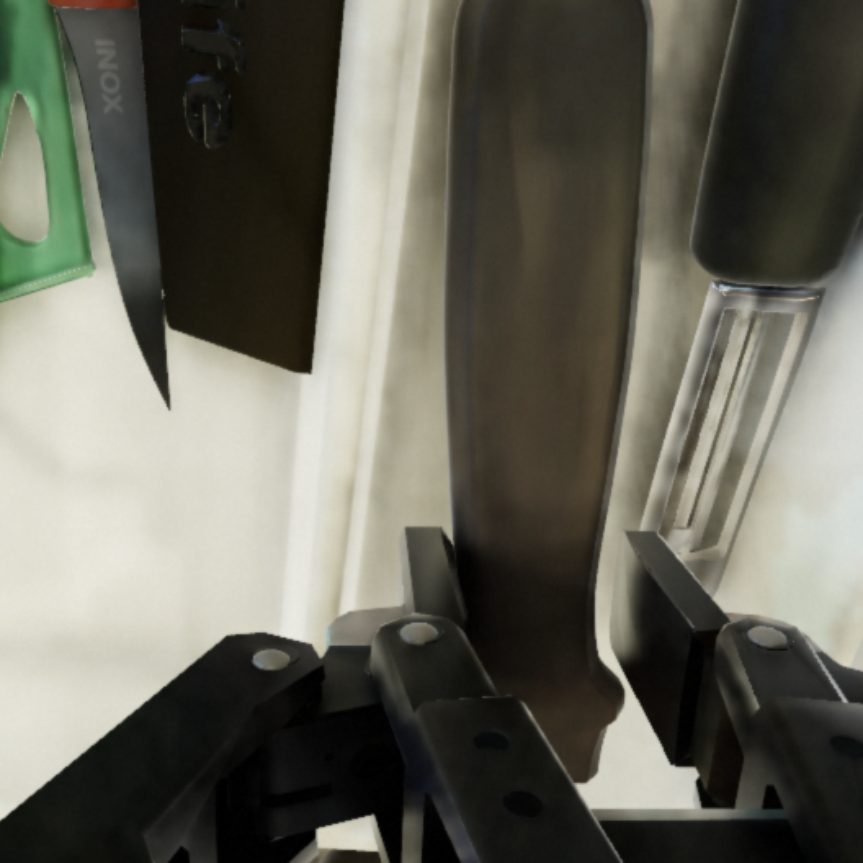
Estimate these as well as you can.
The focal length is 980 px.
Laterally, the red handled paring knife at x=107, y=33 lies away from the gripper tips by 69 mm to the left.
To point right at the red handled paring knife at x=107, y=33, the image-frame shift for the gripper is up.
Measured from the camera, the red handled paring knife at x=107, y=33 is 160 mm away.
